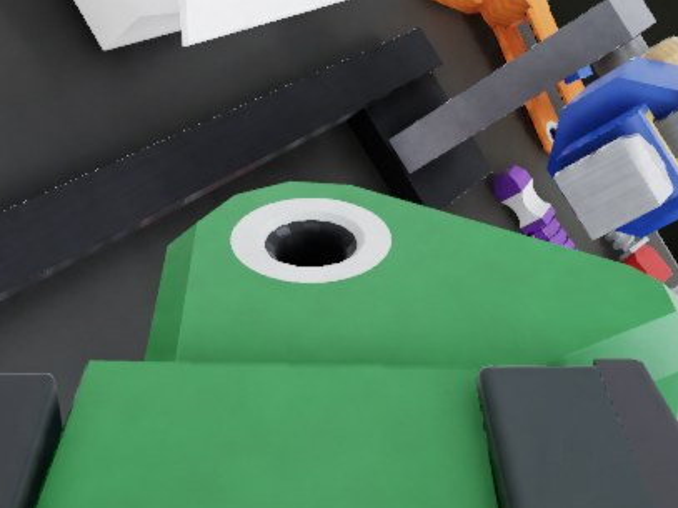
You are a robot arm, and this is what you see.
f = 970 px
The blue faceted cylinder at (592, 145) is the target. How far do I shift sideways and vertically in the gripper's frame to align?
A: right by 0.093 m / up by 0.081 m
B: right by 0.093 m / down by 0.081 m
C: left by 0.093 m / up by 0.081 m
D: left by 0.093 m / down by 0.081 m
B
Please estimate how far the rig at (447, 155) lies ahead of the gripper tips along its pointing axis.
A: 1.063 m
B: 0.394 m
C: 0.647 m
B
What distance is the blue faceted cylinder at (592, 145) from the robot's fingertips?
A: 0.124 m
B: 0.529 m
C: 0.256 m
C
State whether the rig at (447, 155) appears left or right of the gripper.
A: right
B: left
A
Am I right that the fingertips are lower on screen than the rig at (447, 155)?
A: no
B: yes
B
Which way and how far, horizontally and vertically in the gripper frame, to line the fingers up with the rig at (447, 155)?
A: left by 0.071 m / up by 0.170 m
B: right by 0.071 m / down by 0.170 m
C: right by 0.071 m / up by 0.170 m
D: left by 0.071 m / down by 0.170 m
B
